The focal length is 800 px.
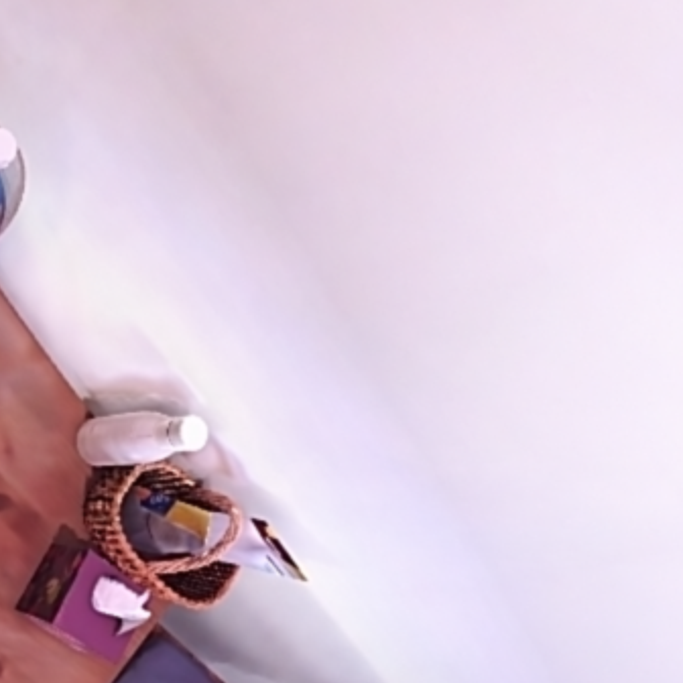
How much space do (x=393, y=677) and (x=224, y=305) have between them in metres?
0.727

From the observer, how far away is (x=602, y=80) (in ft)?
1.585

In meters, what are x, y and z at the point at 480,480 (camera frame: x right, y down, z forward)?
(0.141, 0.141, 0.795)

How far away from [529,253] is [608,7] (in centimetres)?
20.6

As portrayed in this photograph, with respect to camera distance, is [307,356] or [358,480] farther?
[358,480]

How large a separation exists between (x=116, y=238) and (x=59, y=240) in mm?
114

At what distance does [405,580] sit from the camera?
0.998m

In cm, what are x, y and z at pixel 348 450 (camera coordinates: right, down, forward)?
(0.8, 12.1, 88.3)

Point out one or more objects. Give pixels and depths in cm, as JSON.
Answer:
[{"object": "colourful tissue box", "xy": [114, 604], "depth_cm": 94.1}]

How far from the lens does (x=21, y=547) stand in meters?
1.027

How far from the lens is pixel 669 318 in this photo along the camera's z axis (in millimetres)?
562

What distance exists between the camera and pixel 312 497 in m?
0.988

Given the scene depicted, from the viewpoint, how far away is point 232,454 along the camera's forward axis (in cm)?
102.6

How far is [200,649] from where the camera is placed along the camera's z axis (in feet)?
5.453

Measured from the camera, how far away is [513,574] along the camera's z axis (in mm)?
866

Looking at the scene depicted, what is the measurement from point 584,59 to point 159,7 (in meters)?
0.364
